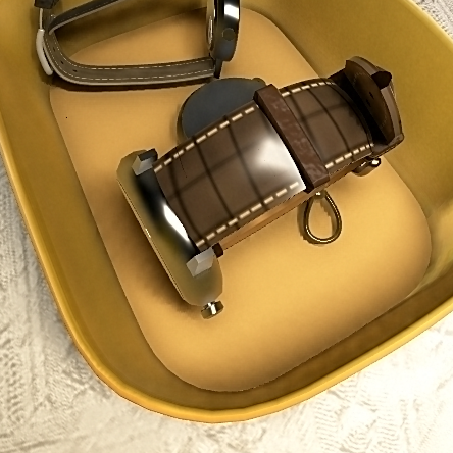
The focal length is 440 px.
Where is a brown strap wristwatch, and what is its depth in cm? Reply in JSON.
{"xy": [249, 169], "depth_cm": 7.9}
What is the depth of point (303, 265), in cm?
12.9
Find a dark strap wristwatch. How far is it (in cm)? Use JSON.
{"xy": [221, 34], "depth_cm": 13.2}
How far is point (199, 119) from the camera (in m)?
0.138
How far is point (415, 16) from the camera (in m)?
0.107
